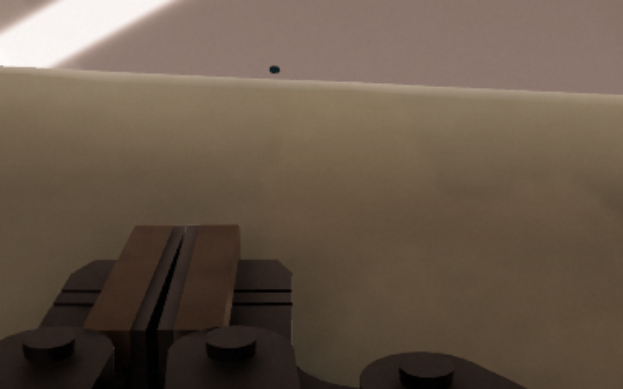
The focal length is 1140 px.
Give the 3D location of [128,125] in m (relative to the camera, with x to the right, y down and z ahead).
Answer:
(-0.032, -0.012, 0.201)

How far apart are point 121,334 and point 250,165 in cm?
7.8

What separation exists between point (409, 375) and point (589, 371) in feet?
0.194

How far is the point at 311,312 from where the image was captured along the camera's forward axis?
162 millimetres

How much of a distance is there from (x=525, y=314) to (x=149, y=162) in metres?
0.069

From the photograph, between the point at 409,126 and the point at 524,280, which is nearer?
the point at 524,280

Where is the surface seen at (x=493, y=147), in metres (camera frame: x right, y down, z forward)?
(0.031, -0.008, 0.195)

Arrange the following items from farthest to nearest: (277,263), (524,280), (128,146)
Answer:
(128,146) → (524,280) → (277,263)

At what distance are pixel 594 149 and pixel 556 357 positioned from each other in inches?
2.05

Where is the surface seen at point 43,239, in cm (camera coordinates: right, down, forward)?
(-4.1, 0.7, 17.4)

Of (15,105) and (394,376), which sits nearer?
(394,376)

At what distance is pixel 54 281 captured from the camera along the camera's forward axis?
0.545 feet

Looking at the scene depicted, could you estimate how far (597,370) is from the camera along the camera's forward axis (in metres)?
0.152

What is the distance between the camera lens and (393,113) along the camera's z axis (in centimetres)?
20.3

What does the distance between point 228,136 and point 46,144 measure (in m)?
0.031

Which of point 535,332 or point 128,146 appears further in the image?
point 128,146

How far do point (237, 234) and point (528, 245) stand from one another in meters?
0.051

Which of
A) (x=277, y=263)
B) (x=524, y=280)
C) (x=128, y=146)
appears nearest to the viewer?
(x=277, y=263)

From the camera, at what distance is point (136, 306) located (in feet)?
0.399

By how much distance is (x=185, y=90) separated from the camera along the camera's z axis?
0.211 meters

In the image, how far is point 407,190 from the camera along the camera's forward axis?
18.5 centimetres

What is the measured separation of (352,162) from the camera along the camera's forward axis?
0.191m

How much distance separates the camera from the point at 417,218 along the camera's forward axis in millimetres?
179
